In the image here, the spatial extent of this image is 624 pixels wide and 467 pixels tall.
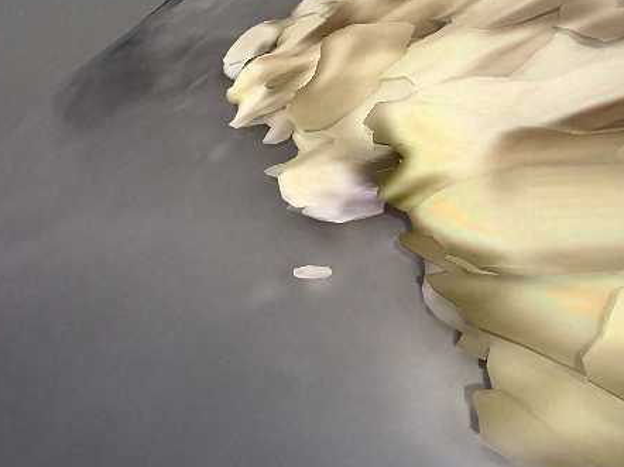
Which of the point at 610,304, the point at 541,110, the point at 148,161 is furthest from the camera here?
the point at 148,161

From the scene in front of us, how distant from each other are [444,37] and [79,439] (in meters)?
0.13

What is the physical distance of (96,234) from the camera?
0.14 m

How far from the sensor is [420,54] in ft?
0.31

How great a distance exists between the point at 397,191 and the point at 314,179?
23 mm

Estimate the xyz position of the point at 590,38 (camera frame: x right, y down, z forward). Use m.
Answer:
(0.053, -0.038, 0.078)

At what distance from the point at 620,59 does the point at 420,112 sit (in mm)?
34

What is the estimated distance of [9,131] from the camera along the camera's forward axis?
26.2 centimetres

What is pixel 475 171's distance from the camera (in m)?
0.07

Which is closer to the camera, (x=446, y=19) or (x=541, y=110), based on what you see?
(x=541, y=110)

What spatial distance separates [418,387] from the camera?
67 mm

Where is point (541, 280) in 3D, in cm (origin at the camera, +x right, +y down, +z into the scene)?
(3.2, 0.6, 5.9)

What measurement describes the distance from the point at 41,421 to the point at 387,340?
0.09m

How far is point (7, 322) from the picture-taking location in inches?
5.13

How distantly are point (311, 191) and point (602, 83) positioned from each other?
57mm

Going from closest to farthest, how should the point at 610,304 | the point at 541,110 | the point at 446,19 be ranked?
the point at 610,304 < the point at 541,110 < the point at 446,19

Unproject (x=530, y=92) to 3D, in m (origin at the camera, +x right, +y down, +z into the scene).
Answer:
(0.041, -0.027, 0.076)

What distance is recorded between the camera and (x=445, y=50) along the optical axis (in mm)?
92

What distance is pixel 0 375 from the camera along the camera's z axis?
0.381ft

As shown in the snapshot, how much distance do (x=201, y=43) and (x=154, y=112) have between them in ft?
0.16

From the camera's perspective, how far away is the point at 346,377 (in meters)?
0.07

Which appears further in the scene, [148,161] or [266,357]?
[148,161]

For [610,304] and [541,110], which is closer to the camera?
[610,304]
